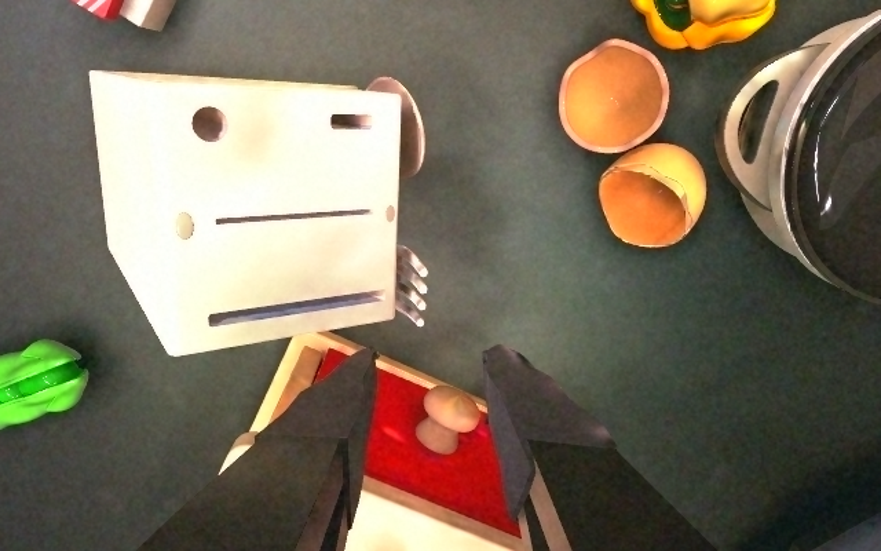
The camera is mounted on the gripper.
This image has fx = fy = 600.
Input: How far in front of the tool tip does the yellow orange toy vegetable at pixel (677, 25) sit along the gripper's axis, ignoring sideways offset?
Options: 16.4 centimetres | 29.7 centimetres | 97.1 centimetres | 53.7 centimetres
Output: 16.4 centimetres
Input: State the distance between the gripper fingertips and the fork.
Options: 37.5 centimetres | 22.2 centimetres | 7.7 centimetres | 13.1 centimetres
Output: 7.7 centimetres
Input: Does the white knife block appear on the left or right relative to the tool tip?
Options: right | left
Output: left
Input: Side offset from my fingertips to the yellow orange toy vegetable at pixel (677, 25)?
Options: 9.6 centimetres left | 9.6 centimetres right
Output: 9.6 centimetres right
